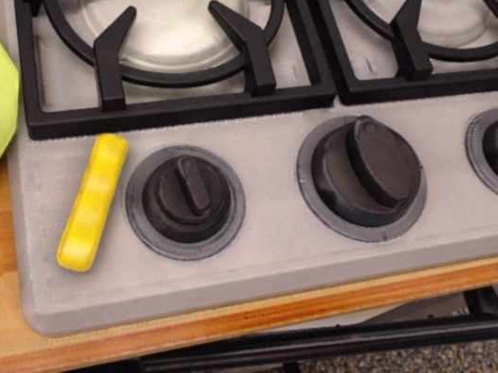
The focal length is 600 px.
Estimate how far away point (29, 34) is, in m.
0.257
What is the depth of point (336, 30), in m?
0.285
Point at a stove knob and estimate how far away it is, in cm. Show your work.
Pixel: (365, 164)
Endpoints: (319, 142), (412, 204)
Apparent size = sqrt((412 - 319)^2 + (204 - 142)^2) = 112 px
Real size: about 4.6 cm
Depth = focal length * real size / apparent size = 600 * 4.6 / 112 = 24.6 cm
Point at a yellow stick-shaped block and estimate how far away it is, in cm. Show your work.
Pixel: (76, 253)
Endpoints: (70, 269), (115, 135)
Apparent size = sqrt((115 - 70)^2 + (269 - 135)^2) = 141 px
Real size: about 5.5 cm
Depth = focal length * real size / apparent size = 600 * 5.5 / 141 = 23.4 cm
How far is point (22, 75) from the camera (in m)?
0.248
